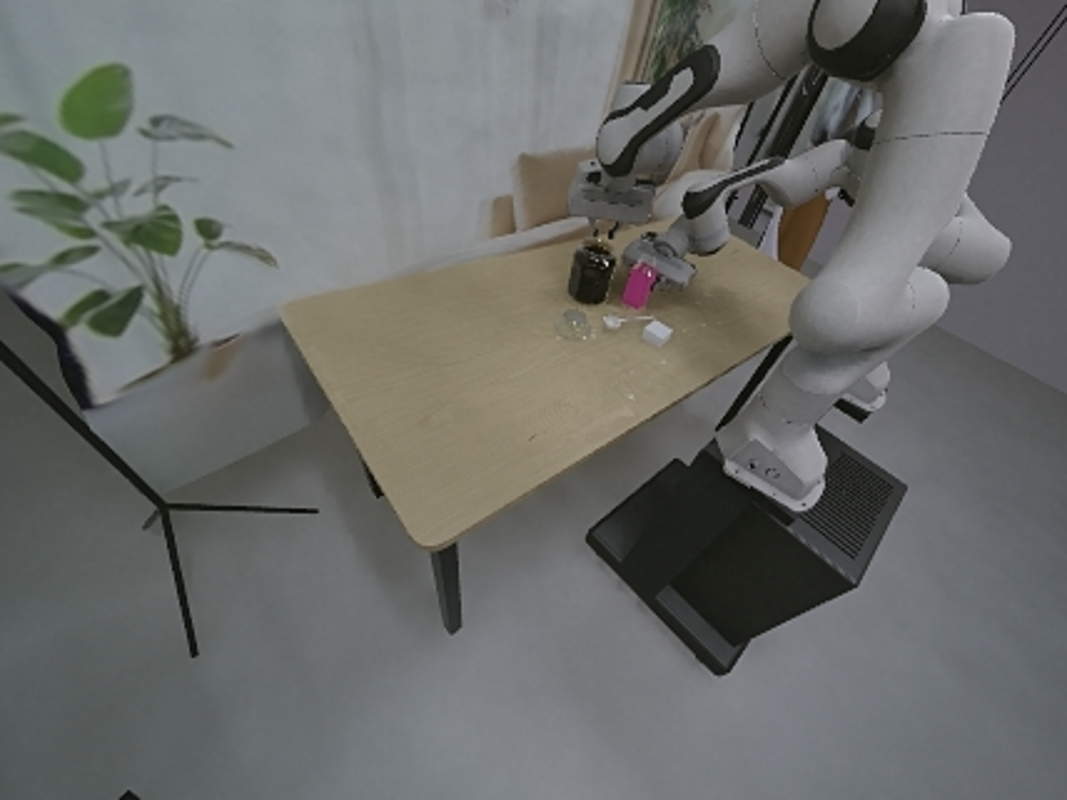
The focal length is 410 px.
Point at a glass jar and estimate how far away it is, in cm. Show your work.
Location: (587, 277)
Opposite edges: (583, 306), (600, 239)
Size in the image = √((600 − 583)² + (306 − 239)²) = 69 px
True size ≈ 17.4 cm
Depth = focal length × true size ÷ size in the image = 410 × 17.4 ÷ 69 = 103.4 cm
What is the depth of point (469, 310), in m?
1.000
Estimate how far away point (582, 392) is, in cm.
88.6
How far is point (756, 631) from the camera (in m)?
1.084
